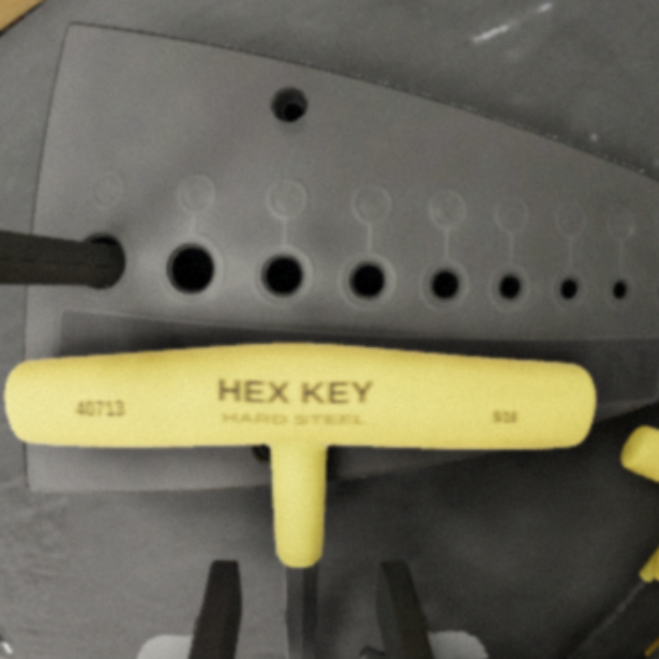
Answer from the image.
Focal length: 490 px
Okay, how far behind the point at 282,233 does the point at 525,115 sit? Approx. 2.2 centimeters.
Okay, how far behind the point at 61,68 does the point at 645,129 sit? Approx. 2.3 centimeters.
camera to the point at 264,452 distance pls Approx. 11.7 centimeters.
